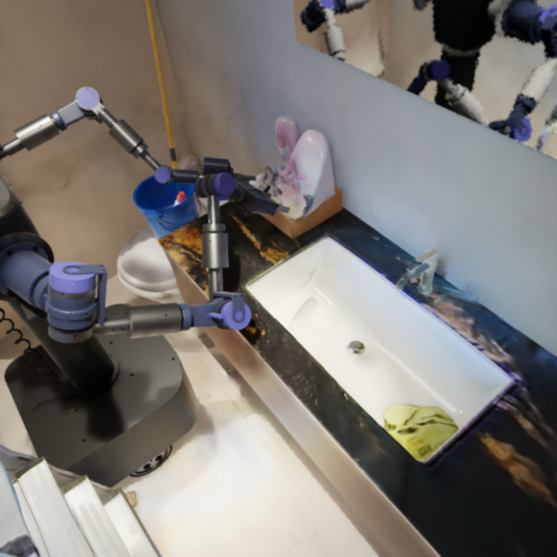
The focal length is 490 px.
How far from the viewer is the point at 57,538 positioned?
1240 millimetres

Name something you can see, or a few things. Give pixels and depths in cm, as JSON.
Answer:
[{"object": "yellow pole", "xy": [158, 70], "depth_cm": 218.1}, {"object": "cardboard box", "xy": [329, 209], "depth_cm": 167.0}]

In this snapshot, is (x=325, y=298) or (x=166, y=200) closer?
(x=325, y=298)

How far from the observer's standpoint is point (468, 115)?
1.094m

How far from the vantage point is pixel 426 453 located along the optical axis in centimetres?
122.2

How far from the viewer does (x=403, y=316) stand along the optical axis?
1.467 meters

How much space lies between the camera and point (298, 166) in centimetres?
159.7

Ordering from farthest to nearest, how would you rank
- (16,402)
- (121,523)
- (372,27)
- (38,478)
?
(16,402) → (121,523) → (38,478) → (372,27)

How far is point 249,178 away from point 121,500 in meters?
1.235

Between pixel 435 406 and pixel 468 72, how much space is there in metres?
0.845

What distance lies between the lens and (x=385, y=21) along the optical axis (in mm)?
1145

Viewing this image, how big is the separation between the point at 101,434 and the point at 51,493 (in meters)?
0.400

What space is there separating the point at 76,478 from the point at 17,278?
80.1cm

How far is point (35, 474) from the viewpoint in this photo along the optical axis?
136.1cm

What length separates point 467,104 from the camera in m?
1.082

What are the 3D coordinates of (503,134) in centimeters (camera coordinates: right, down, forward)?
(47.8, -30.6, 104.8)

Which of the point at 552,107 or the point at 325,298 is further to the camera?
the point at 325,298

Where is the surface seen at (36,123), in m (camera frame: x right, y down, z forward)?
(-0.801, -0.515, 1.635)
